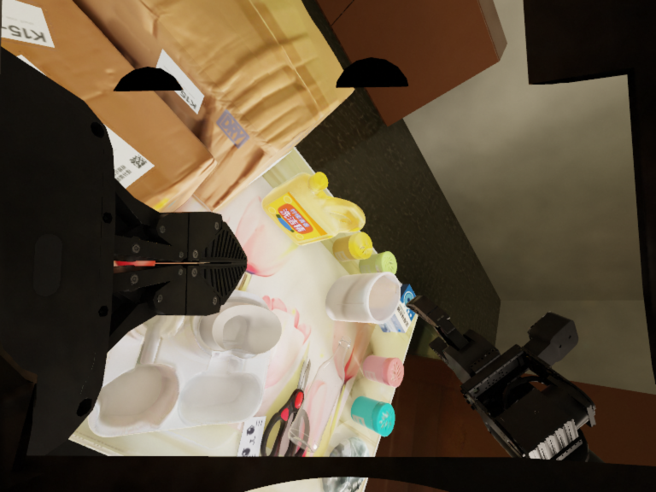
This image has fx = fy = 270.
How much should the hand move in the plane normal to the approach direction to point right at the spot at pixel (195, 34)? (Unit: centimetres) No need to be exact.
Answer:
left: 7 cm, up: 24 cm
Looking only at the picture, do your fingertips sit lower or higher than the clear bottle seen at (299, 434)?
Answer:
higher
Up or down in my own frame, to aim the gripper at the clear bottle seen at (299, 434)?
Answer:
down
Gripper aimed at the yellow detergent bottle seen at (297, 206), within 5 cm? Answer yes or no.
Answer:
no
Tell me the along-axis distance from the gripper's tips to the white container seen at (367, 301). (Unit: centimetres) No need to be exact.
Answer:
approximately 33 cm
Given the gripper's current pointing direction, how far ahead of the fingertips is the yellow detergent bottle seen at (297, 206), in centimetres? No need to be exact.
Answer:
approximately 27 cm
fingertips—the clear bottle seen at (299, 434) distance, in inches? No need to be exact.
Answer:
approximately 16 in
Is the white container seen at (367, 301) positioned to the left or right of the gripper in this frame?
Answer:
right
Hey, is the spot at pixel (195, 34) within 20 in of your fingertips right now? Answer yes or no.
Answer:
yes
